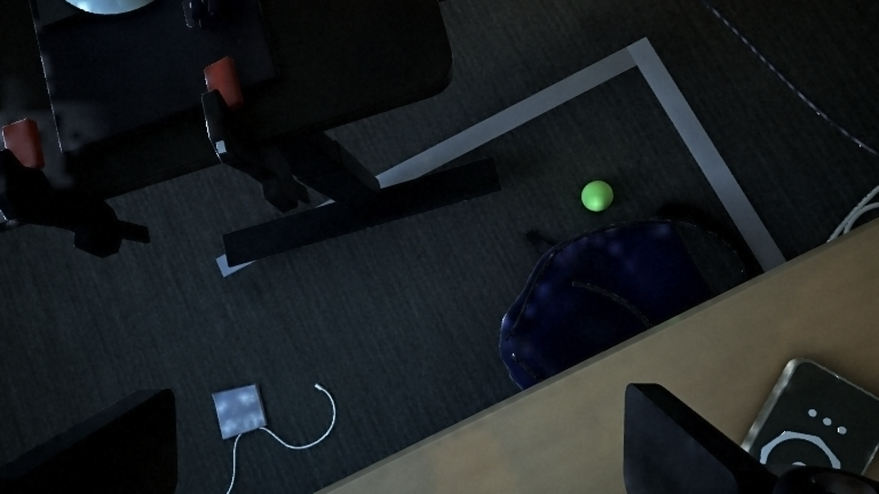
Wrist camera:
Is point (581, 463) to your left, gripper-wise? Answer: No.
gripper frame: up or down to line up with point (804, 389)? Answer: Down.
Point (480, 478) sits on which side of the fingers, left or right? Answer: Right.
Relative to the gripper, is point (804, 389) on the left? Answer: No.
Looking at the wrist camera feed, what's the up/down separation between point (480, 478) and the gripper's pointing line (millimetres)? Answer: Down by 161 millimetres.
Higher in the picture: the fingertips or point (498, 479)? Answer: The fingertips.
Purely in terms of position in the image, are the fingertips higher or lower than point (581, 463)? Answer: Higher.
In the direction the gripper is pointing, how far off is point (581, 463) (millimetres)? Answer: 275 millimetres.
